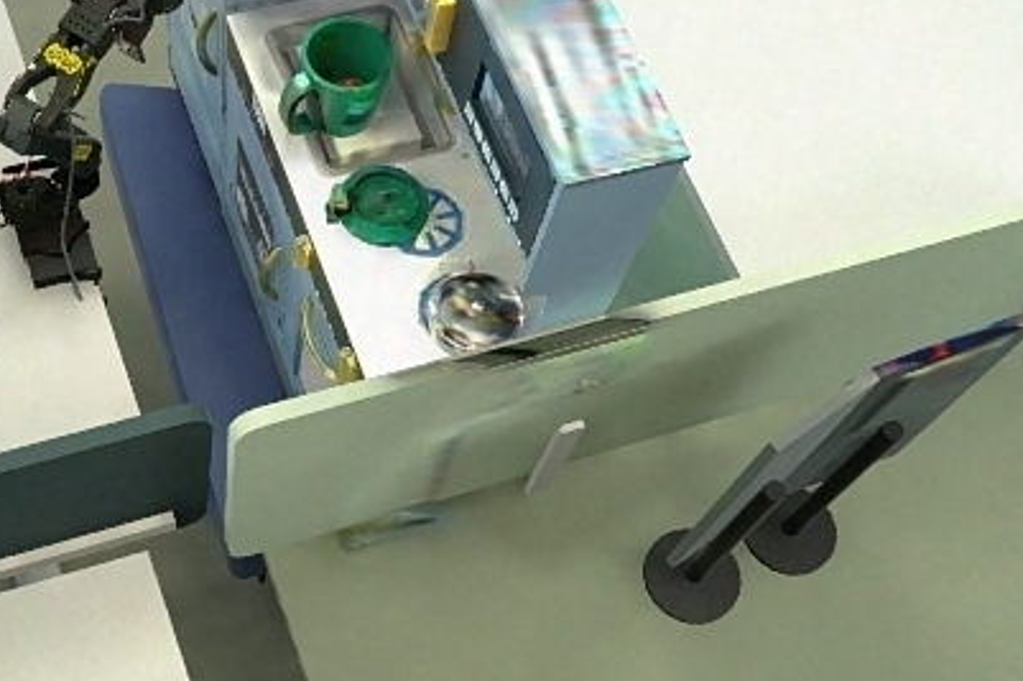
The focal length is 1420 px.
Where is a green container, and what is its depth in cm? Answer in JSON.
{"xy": [338, 47], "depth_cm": 157.6}
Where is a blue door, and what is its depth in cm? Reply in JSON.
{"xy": [195, 80], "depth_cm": 195.8}
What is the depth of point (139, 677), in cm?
147.8
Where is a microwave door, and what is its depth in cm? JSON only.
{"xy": [496, 144], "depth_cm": 130.3}
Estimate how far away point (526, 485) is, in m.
1.741
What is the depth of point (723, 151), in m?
1.996
